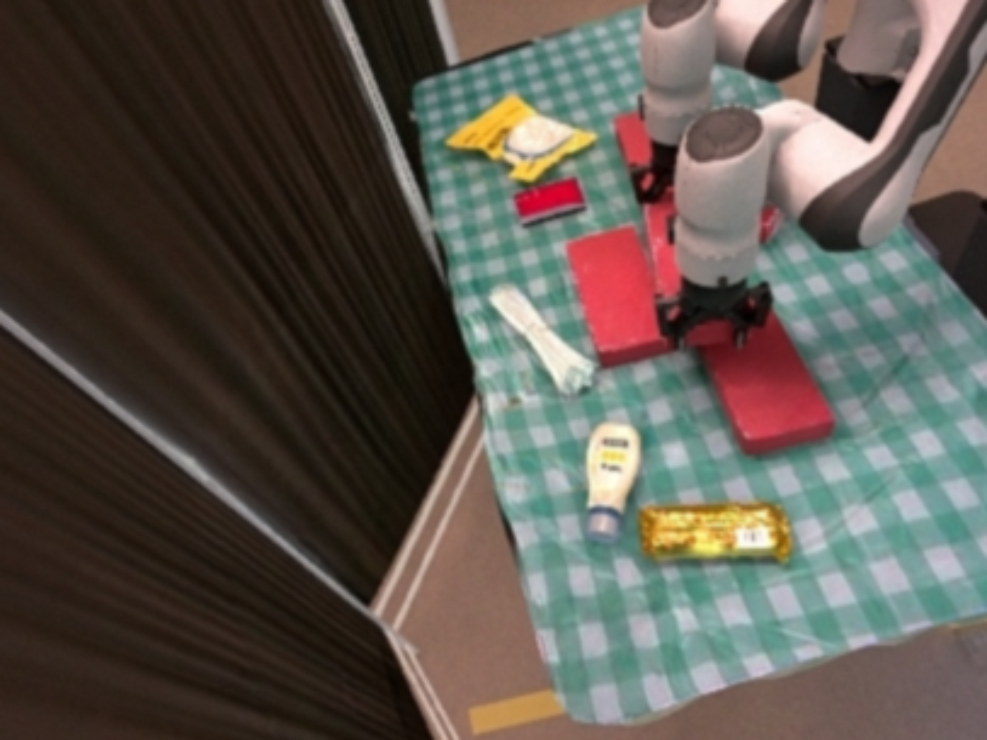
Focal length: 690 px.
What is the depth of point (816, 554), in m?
0.815
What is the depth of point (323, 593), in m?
1.109
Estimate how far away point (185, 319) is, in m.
0.840
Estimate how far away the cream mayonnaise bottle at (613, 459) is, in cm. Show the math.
Physical span ≈ 11.7 cm
Opposite edges: (613, 422), (613, 508)
Span in the image = 508 − 422 = 86 px
Distance from the camera = focal length × physical span / span in the image = 690 × 11.7 / 86 = 93.9 cm
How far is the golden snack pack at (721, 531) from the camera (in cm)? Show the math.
Physical span ≈ 17.6 cm
Opposite edges: (640, 531), (790, 531)
Span in the image = 790 − 640 = 150 px
Distance from the camera = focal length × physical span / span in the image = 690 × 17.6 / 150 = 81.0 cm
